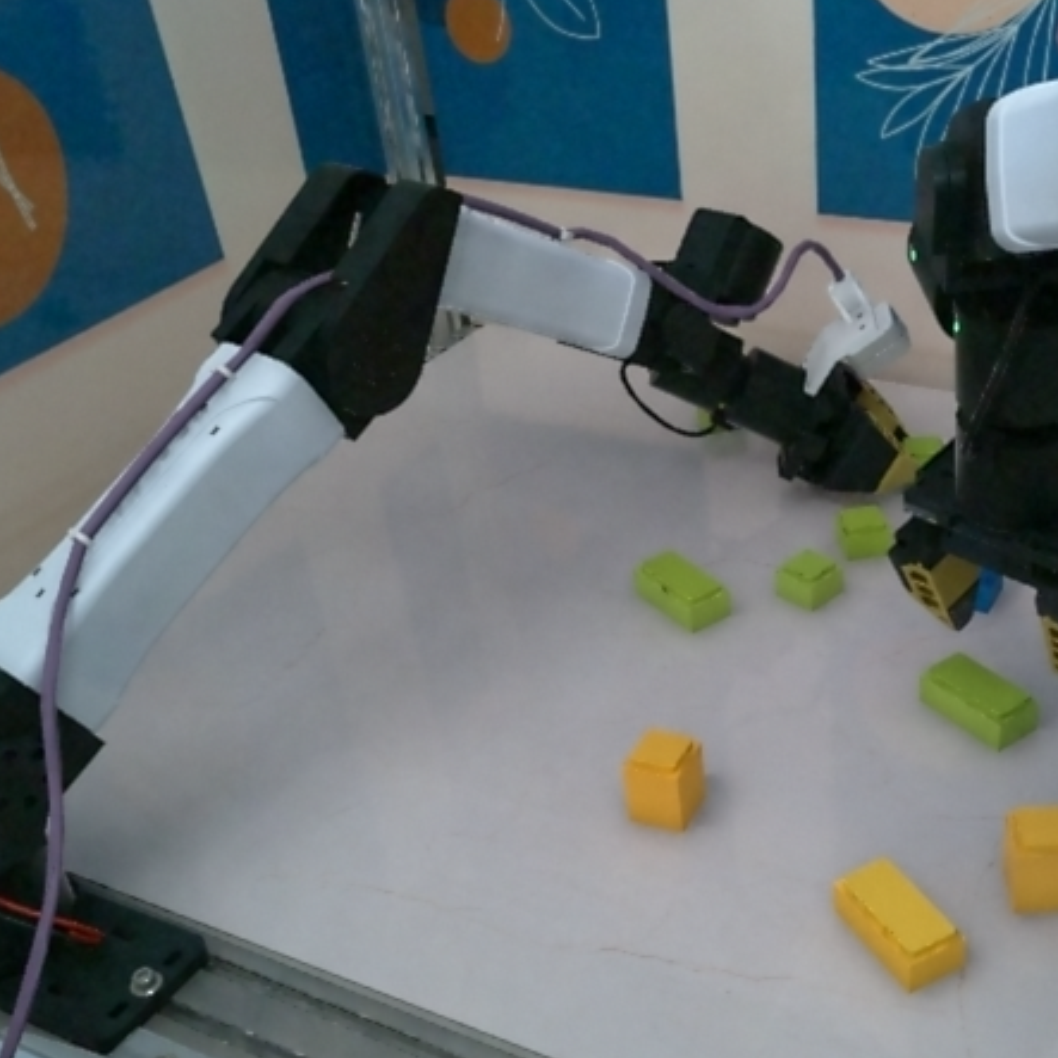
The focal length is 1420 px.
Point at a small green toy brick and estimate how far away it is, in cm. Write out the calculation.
Location: (806, 576)
Opposite edges: (781, 566), (837, 594)
Apparent size = √((837 − 781)² + (594 − 566)²) = 63 px
Physical size ≈ 4.2 cm
Depth = focal length × physical size ÷ apparent size = 1420 × 4.2 ÷ 63 = 94.7 cm
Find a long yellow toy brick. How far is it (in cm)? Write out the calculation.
Location: (865, 892)
Opposite edges: (849, 874), (945, 974)
Apparent size = √((945 − 849)² + (974 − 874)²) = 139 px
Physical size ≈ 6.6 cm
Depth = focal length × physical size ÷ apparent size = 1420 × 6.6 ÷ 139 = 67.4 cm
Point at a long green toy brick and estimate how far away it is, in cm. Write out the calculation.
Location: (1006, 708)
Opposite edges: (929, 668), (1029, 733)
Apparent size = √((1029 − 929)² + (733 − 668)²) = 119 px
Physical size ≈ 6.8 cm
Depth = focal length × physical size ÷ apparent size = 1420 × 6.8 ÷ 119 = 81.1 cm
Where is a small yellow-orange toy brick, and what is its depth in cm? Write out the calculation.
Location: (1032, 880)
Opposite edges: (1040, 807), (1046, 911)
Apparent size = √((1046 − 1040)² + (911 − 807)²) = 104 px
Physical size ≈ 5.1 cm
Depth = focal length × physical size ÷ apparent size = 1420 × 5.1 ÷ 104 = 69.6 cm
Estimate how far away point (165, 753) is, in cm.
83.4
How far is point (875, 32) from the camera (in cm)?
106.8
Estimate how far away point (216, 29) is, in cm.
108.6
